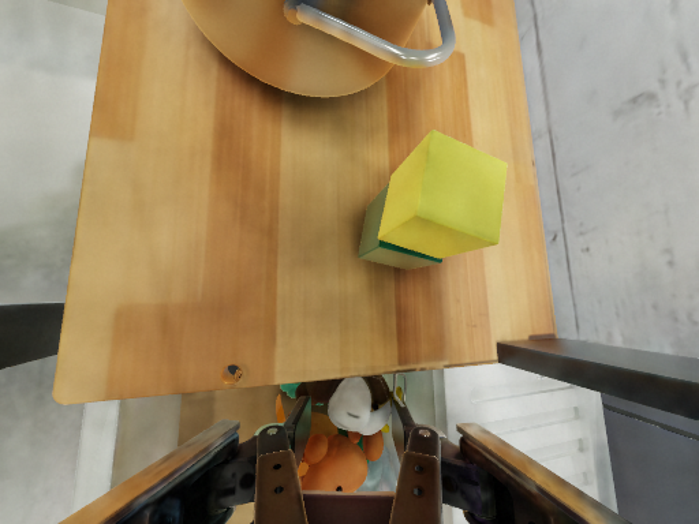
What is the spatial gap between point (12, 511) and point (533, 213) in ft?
3.25

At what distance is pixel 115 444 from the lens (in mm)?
97

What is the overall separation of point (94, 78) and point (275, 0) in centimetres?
90.5

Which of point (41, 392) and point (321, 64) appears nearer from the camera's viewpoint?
point (321, 64)

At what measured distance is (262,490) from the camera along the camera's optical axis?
63 millimetres

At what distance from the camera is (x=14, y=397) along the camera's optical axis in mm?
489

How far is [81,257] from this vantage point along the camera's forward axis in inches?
3.63

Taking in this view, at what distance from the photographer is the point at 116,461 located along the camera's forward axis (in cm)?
9.8

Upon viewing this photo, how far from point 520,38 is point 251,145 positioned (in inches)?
8.59

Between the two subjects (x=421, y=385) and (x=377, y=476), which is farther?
(x=377, y=476)

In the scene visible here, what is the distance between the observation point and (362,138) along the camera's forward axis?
0.13m

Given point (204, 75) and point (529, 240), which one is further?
point (529, 240)

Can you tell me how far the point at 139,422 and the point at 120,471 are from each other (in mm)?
18

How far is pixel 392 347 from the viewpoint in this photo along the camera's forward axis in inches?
4.74

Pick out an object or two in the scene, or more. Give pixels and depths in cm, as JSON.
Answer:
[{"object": "green cube", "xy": [388, 251], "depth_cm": 9.8}, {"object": "yellow cube", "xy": [445, 212], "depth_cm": 6.8}]

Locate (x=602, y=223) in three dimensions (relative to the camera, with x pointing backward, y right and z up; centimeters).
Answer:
(-13.0, 13.9, 2.1)

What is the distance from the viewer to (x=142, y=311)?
0.312 feet

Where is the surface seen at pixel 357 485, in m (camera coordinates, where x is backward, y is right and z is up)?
(-0.141, 0.004, -0.132)
